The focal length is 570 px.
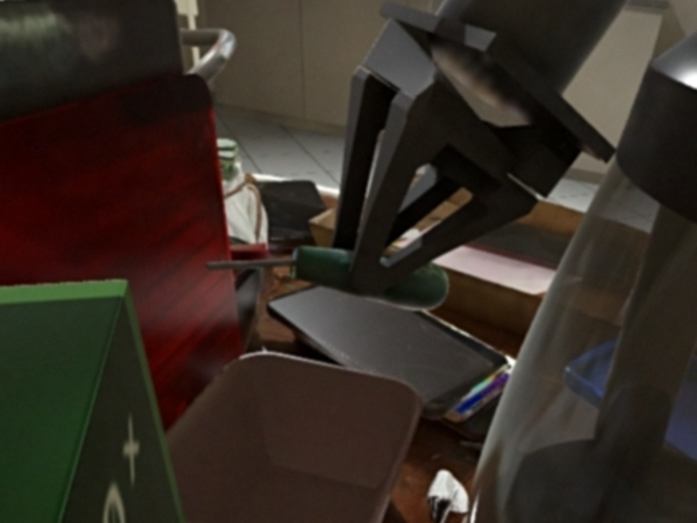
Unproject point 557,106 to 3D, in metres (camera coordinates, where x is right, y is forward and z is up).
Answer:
(0.070, 0.184, 0.048)

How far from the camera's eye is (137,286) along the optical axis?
24.7 cm

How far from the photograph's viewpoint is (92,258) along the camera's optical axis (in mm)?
222

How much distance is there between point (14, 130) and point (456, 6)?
0.477ft

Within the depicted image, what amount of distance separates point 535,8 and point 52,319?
17.1cm

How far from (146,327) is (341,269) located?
8.7cm

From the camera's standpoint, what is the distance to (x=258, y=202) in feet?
1.55

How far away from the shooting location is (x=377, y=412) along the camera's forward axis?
10.84 inches

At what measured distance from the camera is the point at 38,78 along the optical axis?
200 mm

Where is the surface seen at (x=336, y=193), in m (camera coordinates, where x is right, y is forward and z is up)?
(-0.003, 0.662, 0.068)

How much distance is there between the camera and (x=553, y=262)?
0.48 metres

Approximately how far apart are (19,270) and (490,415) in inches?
9.44

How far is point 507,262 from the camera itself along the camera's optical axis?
0.50m

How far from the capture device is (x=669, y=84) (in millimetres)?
105

